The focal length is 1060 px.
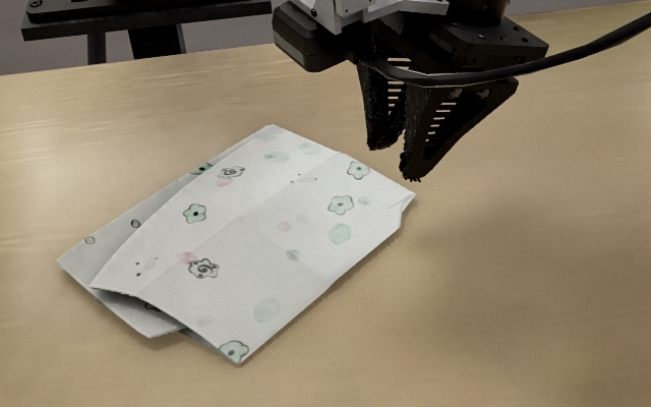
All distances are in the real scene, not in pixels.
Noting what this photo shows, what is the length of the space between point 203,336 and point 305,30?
0.599 feet

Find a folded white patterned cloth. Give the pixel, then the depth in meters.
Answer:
(162, 264), 0.627 meters

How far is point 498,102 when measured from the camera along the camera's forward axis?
592 millimetres

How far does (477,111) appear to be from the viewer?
1.948ft

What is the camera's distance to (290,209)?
0.67m

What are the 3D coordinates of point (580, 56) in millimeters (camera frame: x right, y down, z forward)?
(121, -70, 506)

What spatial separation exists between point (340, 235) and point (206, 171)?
10.8cm

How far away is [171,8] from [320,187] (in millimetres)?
289

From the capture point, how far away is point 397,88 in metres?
0.62

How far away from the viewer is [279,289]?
2.033 feet

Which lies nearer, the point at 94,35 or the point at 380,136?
the point at 380,136

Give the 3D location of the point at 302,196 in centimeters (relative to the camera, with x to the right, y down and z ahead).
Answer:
(-1.5, -0.4, 67.5)

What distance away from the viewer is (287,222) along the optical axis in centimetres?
65.7

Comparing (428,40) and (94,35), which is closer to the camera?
(428,40)

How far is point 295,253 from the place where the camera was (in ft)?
2.09

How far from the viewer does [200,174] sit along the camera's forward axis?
709 millimetres

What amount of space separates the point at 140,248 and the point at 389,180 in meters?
0.17
